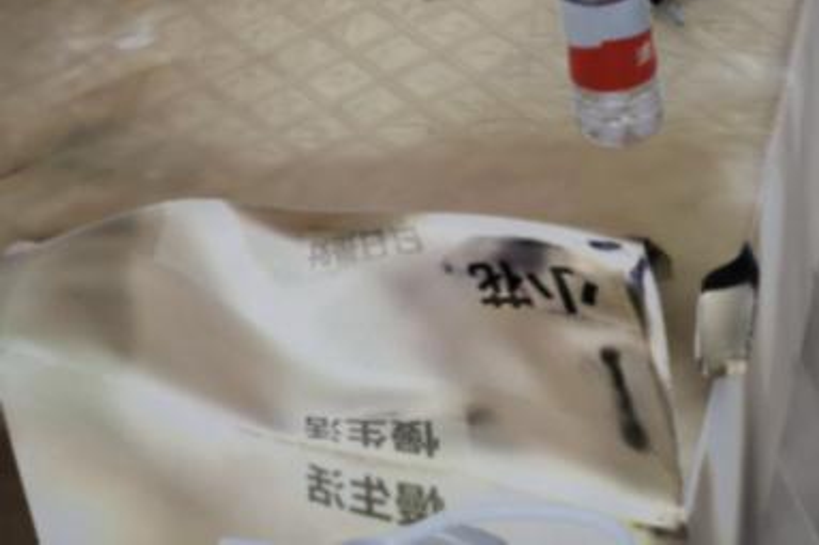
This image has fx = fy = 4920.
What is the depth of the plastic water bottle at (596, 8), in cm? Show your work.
Real size ≈ 6.1 cm
Edges: (560, 14), (649, 0)
Size in pixels = √((649 − 560)² + (14 − 0)²) = 90 px
Distance = focal length × real size ÷ size in pixels = 4920 × 6.1 ÷ 90 = 333.5 cm
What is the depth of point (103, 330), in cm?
296.7
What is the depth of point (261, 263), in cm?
306.3
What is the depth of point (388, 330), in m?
3.025
